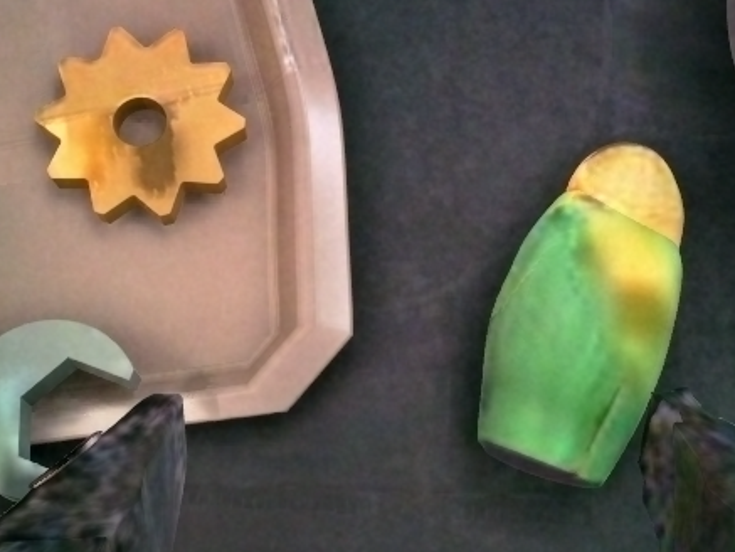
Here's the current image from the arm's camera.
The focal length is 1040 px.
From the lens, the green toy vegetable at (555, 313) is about 236 mm away.
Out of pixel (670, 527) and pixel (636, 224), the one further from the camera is pixel (636, 224).
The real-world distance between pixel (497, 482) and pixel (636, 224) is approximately 72 mm.
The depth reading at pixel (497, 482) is 261 mm.
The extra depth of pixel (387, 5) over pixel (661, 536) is 172 mm.
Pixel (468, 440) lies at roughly 264 mm from the camera.
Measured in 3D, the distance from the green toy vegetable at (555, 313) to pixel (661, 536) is 120 mm.
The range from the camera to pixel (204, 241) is 268 mm.
